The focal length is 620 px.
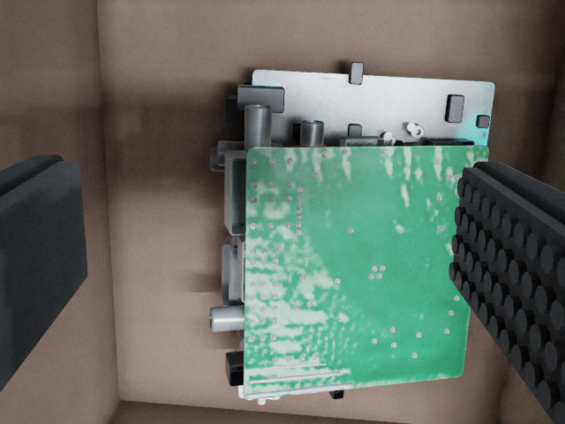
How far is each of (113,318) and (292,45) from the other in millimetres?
141

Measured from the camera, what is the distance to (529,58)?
22.6 cm

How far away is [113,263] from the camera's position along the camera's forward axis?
26.6 centimetres

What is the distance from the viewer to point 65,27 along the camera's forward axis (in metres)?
0.206

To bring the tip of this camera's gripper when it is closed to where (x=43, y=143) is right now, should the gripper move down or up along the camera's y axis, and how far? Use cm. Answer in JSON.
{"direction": "up", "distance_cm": 2.2}

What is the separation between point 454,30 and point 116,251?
16.2cm

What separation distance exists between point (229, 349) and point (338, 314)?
0.071 m

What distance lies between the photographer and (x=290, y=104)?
0.732 feet

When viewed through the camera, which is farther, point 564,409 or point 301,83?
point 301,83

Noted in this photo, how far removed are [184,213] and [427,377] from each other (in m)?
0.118

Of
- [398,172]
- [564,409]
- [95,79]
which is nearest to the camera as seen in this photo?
[564,409]

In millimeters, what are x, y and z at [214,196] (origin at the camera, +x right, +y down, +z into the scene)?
(-28, -6, 253)

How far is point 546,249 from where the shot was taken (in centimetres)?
6.8

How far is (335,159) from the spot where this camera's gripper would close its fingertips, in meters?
0.102

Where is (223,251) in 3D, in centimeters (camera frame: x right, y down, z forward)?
(-2.3, 1.6, 24.4)

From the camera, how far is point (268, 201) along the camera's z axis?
20.7 centimetres

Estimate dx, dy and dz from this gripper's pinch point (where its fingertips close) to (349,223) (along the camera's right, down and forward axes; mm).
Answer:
(26, 4, 106)

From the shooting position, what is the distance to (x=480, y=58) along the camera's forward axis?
0.227m

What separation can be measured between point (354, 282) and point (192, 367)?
9.9 centimetres

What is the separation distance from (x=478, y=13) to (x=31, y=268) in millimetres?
193

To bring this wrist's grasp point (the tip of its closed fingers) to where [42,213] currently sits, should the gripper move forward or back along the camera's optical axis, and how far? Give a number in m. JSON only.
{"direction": "back", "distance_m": 0.026}

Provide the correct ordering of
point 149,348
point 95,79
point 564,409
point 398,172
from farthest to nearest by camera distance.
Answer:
point 149,348 > point 95,79 > point 398,172 > point 564,409

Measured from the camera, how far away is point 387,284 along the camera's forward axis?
22.6 cm

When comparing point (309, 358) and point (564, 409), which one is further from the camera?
point (309, 358)

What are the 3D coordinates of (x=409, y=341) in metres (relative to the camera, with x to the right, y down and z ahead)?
(0.048, 0.049, 0.235)

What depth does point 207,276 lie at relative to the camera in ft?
0.867

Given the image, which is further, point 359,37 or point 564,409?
point 359,37
